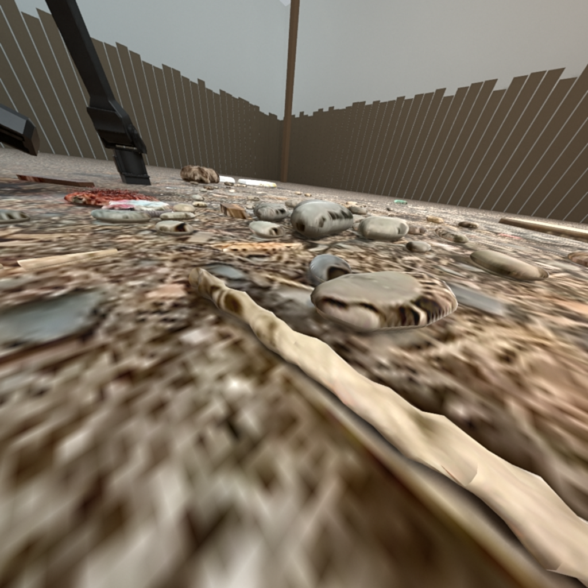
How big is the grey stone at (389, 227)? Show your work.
Real size ~ 8.2 cm
Opposite edges: (358, 227), (408, 227)
Apparent size = 408 - 358 = 50 px
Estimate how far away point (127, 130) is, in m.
0.467
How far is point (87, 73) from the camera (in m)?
0.395
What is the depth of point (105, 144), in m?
0.486
